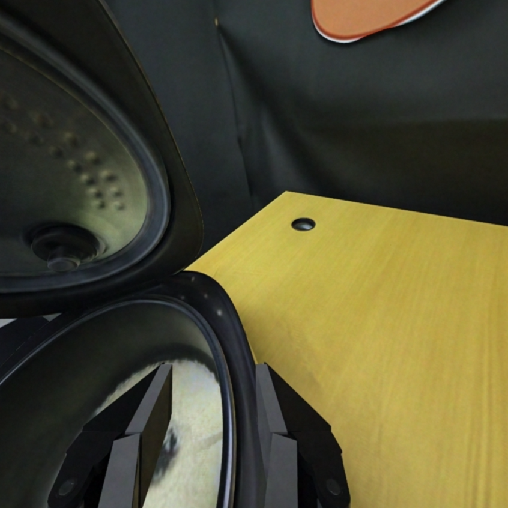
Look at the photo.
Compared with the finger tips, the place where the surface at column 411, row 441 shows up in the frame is lower.
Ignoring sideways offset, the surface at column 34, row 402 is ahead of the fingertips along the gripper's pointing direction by 7.0 cm.
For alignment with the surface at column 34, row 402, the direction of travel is left.
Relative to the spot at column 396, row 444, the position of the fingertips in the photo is higher.
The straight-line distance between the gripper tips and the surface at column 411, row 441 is 23.4 cm.
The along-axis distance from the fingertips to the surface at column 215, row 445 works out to 6.8 cm.
